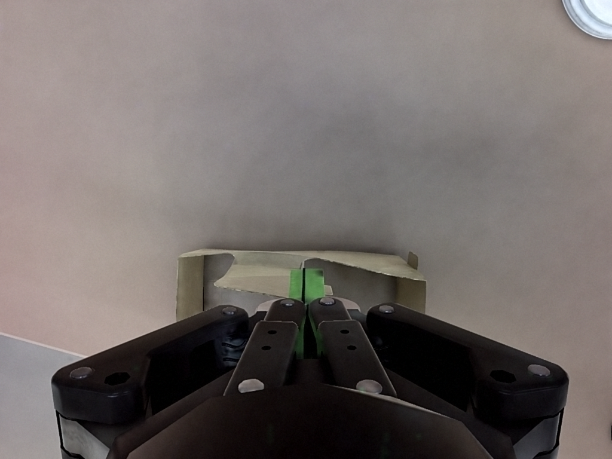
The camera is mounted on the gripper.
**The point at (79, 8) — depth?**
0.380 meters

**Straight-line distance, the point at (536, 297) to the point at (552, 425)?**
0.357 meters

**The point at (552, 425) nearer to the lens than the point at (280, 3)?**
Yes

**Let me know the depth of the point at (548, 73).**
0.393 meters

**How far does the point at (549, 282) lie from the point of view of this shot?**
0.436 meters

